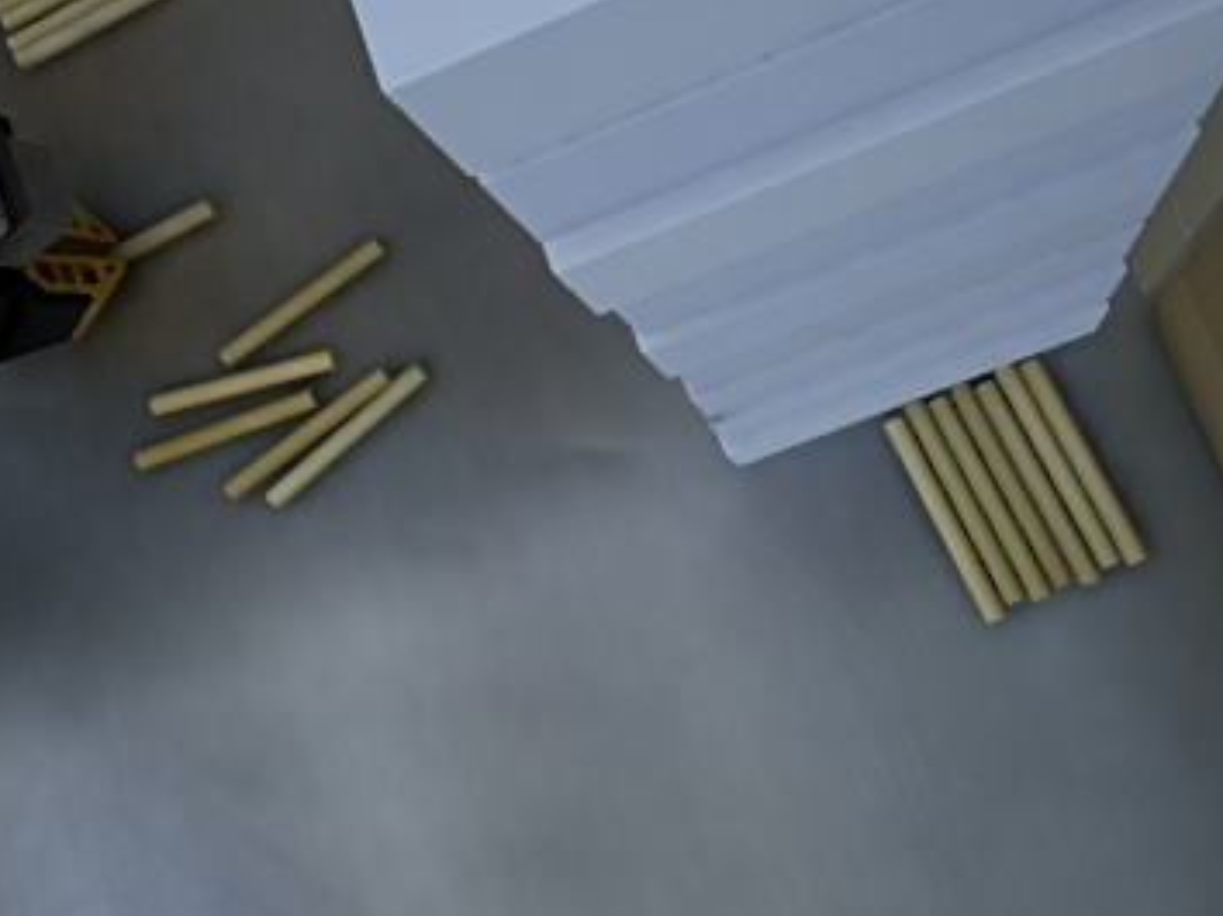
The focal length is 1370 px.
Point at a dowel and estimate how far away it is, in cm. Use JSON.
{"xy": [1079, 547], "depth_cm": 55.0}
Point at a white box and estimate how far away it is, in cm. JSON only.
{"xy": [1159, 29], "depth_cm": 25.9}
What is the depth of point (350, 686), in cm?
61.0
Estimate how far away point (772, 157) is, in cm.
26.9
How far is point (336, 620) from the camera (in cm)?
61.6
